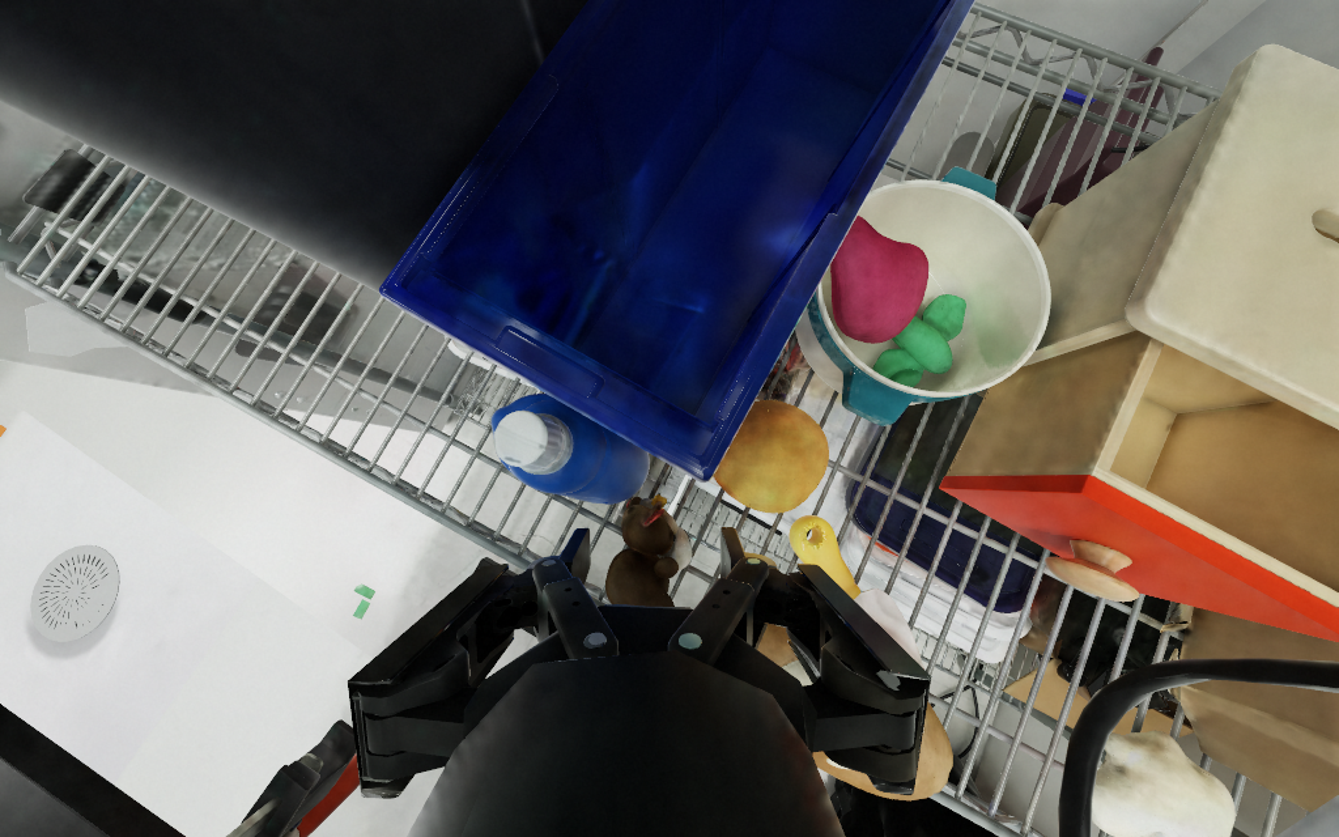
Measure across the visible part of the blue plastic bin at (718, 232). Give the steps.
Actual size ≈ 13.1 cm
Opposite edges: (535, 73), (841, 243)
Size in the image = √((841 − 535)² + (243 − 73)²) = 350 px
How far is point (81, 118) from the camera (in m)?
0.09
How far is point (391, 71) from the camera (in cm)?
11.4
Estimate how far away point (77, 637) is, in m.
0.95
